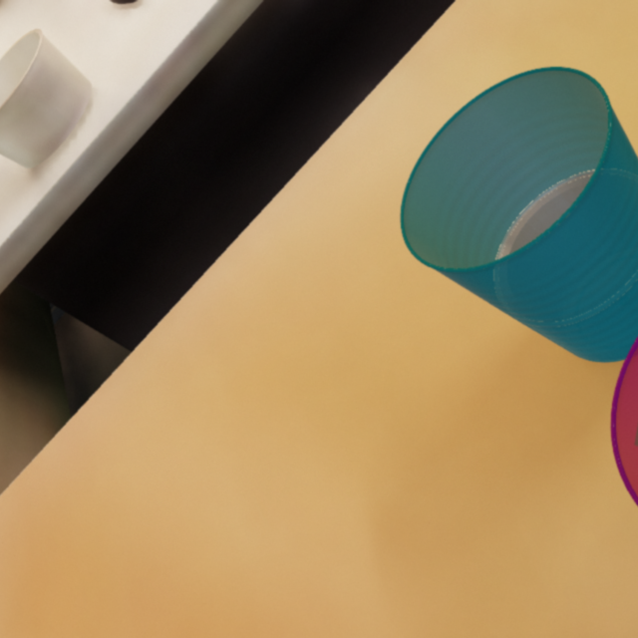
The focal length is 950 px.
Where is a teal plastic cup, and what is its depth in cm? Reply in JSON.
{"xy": [509, 163], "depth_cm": 32.9}
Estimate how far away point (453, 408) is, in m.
0.367
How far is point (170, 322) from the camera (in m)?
0.548
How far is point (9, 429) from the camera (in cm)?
83.4
